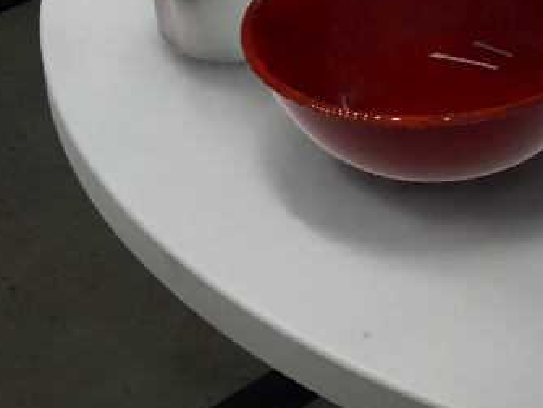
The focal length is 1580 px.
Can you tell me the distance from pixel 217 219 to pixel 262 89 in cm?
10.1

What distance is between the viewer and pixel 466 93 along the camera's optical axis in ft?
2.331

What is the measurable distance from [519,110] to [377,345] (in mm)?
104

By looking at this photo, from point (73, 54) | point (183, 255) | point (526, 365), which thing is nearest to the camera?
point (526, 365)

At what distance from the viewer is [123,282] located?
5.791 feet

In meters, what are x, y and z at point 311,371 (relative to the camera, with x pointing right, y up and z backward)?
(0.015, -0.063, -0.597)

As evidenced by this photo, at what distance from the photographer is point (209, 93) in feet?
2.430

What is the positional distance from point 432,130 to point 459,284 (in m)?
0.060

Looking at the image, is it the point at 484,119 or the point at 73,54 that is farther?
the point at 73,54

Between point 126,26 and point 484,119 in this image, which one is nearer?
point 484,119

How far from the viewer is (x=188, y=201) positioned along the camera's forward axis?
671 millimetres

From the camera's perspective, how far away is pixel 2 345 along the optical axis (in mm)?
1696

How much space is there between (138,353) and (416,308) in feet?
3.574

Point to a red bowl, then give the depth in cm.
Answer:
(359, 49), 72.7 cm

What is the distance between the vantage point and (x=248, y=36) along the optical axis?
664 mm

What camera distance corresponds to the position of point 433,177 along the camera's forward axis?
64.0 cm

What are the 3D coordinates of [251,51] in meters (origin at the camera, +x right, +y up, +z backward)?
(-0.008, 0.063, -0.654)

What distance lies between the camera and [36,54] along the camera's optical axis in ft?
7.225
